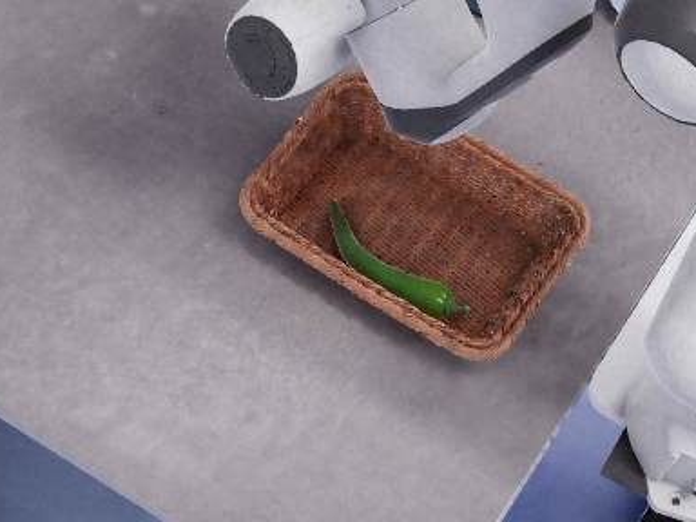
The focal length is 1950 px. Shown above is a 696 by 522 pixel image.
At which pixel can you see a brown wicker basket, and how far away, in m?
(559,243), 1.801 m

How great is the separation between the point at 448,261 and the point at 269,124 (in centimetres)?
23.4

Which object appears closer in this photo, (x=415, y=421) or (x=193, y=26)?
(x=415, y=421)

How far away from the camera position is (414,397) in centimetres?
178.6

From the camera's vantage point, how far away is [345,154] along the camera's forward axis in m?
1.89

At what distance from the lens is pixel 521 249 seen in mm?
1839

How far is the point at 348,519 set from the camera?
5.694ft

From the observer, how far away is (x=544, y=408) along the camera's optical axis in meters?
1.78

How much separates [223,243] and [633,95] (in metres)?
0.43

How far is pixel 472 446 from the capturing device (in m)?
1.76

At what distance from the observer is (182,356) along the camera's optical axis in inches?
71.04

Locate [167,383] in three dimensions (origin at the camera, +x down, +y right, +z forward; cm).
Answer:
(11.3, -16.6, 179.3)

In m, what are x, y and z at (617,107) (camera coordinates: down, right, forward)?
(-0.151, 0.266, 1.919)

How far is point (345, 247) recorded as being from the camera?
1.82 meters

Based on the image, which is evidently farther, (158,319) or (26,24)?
(26,24)

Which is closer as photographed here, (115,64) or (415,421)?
(415,421)

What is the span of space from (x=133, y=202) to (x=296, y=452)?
302 mm

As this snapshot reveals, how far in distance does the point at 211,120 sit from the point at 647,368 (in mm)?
490
